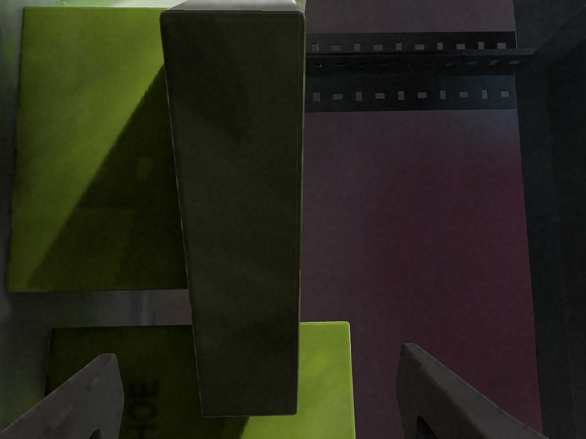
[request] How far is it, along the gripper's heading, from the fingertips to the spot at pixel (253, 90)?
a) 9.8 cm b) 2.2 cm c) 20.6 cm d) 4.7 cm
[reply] d
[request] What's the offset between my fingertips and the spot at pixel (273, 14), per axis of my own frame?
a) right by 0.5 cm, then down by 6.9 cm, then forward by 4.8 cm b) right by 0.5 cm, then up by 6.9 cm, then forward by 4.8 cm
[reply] b
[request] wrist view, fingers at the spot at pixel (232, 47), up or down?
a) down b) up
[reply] b
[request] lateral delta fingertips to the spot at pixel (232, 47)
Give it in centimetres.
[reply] Left by 0.5 cm.
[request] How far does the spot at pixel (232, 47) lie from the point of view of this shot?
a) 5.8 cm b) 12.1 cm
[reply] b
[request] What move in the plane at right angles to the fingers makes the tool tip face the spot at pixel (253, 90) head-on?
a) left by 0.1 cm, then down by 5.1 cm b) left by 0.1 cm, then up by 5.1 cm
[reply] b
